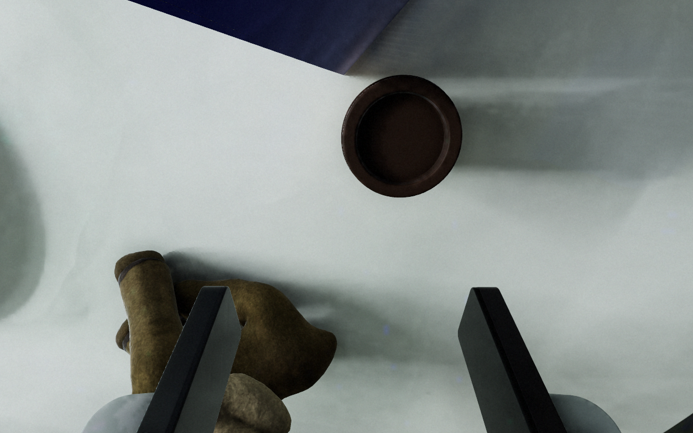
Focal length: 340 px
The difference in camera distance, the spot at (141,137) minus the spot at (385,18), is 5.1 cm.
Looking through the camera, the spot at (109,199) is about 21.8 cm away.
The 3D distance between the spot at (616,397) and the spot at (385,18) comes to 28.9 cm.
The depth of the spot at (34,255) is 23.4 cm.
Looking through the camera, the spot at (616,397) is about 24.1 cm away.
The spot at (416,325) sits 23.3 cm from the camera.
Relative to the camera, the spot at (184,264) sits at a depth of 22.9 cm.
